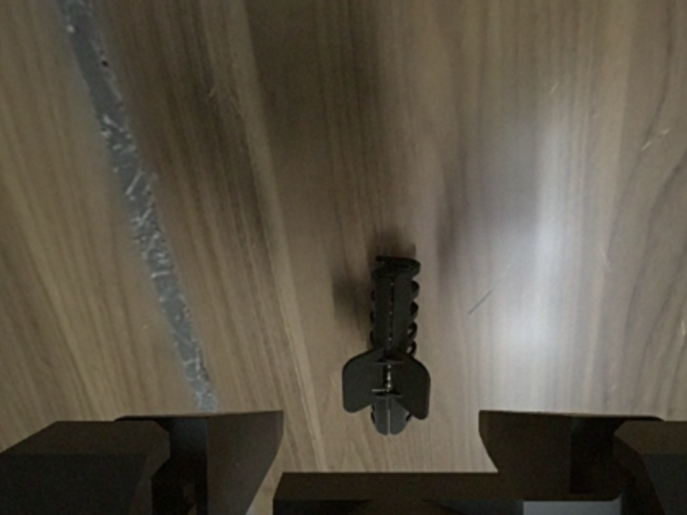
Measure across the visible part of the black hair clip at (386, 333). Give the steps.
Real size ~ 10.6 cm
Edge pixels: (386, 256), (386, 435)
Size in the image = 435 - 256 = 179 px
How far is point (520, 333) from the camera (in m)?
0.25
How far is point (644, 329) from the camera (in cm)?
23.8
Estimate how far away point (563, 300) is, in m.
0.24
